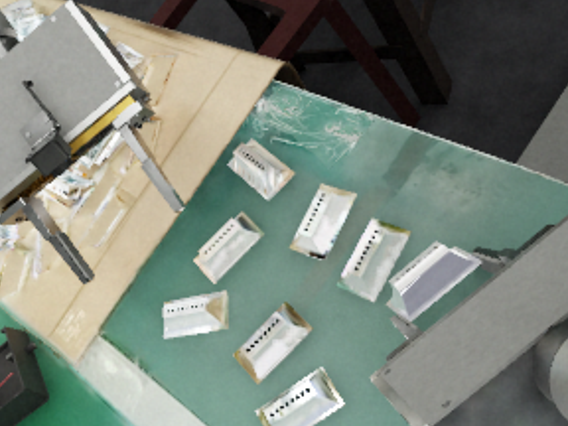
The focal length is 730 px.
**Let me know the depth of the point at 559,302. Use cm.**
roughly 36.7 centimeters

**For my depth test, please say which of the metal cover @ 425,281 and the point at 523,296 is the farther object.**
the metal cover @ 425,281

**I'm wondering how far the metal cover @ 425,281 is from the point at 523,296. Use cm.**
roughly 12.5 centimeters

